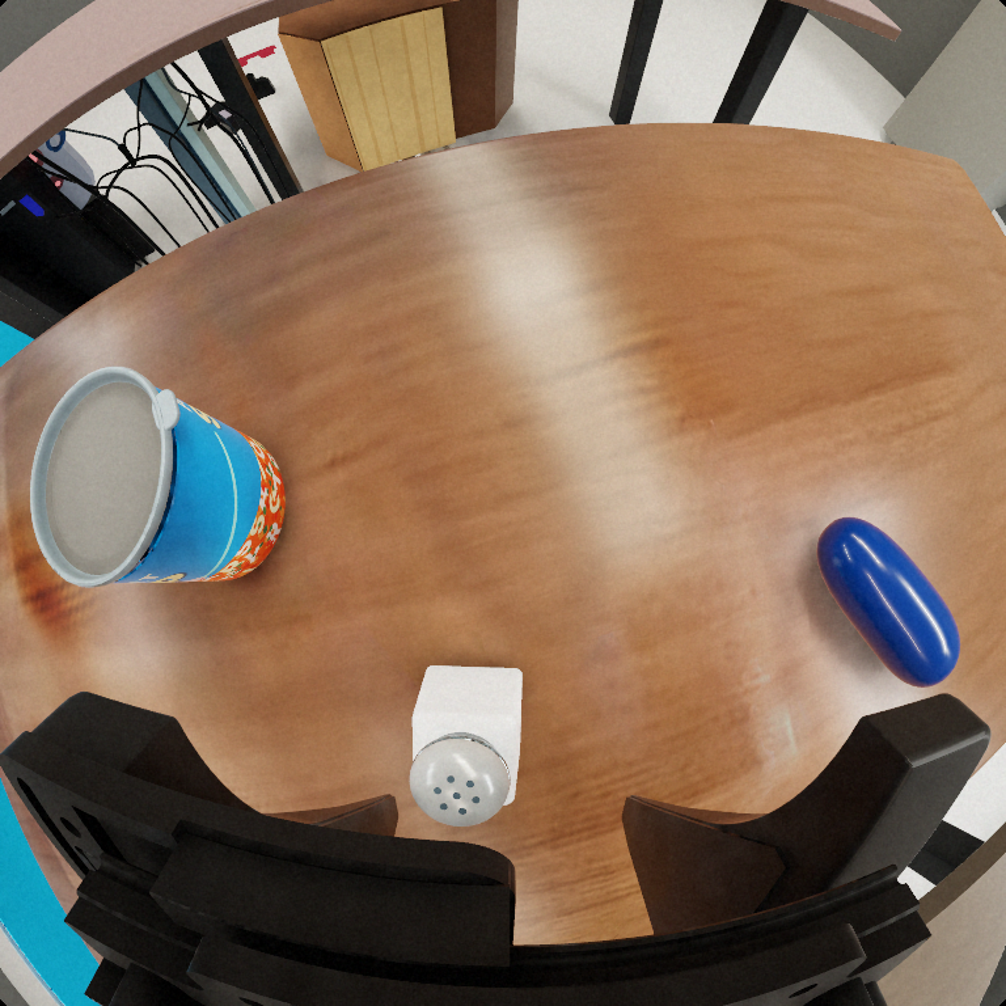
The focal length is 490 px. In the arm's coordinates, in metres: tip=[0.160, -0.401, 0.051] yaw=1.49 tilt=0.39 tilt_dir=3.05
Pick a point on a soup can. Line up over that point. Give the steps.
Soup can: at (111, 474)
Spot straight below the gripper: (508, 758)
Gap right in the image ≈ -0.122 m
Gap up in the image ≈ 0.102 m
Image right, in the arm's axes = (cos(yaw), sin(yaw)) = (cos(1.49), sin(1.49)) = (0.081, 0.997)
Image up, in the arm's axes = (-sin(yaw), cos(yaw)) = (-0.997, 0.081)
Move = gap right × image right + gap up × image up = -0.122 × (0.081, 0.997) + 0.102 × (-0.997, 0.081) = (-0.112, -0.113) m
Goal = tip + move = (0.160, -0.401) + (-0.112, -0.113) = (0.048, -0.514) m
Length of the move = √((-0.112)² + (-0.113)²) = 0.159 m
Lined up already (within 0.02 m)? 0.159 ≥ 0.02, so no
